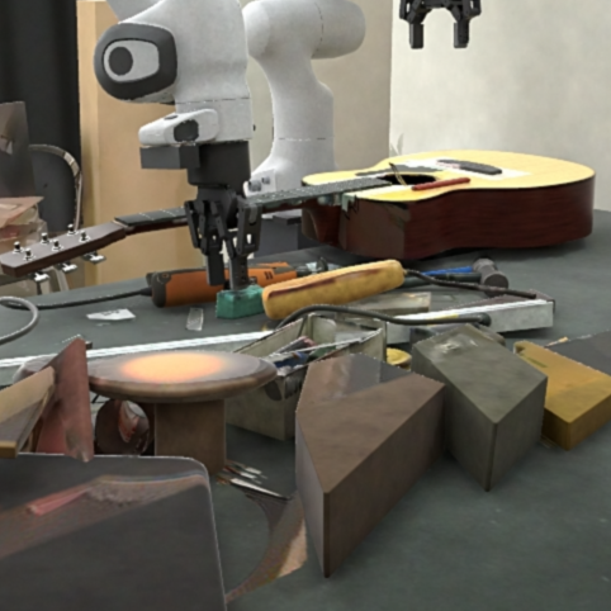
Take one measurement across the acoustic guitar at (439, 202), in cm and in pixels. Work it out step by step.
True size ~ 44.1 cm
Edges: (301, 217), (595, 187)
Size in pixels = sqrt((595 - 301)**2 + (217 - 187)**2) = 296 px
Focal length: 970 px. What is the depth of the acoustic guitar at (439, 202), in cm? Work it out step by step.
Depth = focal length * true size / size in pixels = 970 * 44.1 / 296 = 144.5 cm
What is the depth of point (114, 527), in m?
0.581
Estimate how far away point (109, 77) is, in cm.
110.4
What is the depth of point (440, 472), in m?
0.746
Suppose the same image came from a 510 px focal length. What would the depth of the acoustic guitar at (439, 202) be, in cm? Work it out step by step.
Depth = focal length * true size / size in pixels = 510 * 44.1 / 296 = 76.0 cm
